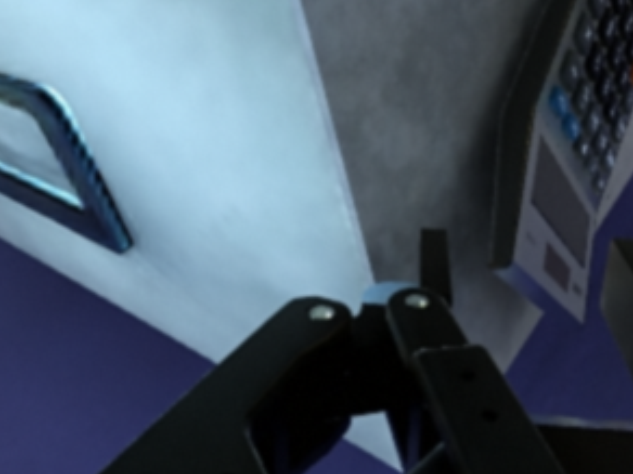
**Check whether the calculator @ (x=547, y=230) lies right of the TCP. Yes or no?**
yes

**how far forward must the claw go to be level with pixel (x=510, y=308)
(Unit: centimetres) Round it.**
8

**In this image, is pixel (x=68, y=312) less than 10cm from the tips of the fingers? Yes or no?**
no

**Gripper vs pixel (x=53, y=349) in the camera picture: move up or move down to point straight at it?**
down

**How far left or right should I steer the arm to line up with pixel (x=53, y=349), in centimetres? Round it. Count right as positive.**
-26

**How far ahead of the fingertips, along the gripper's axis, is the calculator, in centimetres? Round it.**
4

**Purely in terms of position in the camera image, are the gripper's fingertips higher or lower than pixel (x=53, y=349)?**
higher

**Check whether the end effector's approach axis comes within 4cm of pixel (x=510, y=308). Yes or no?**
no

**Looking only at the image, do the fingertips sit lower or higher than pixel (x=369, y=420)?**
higher

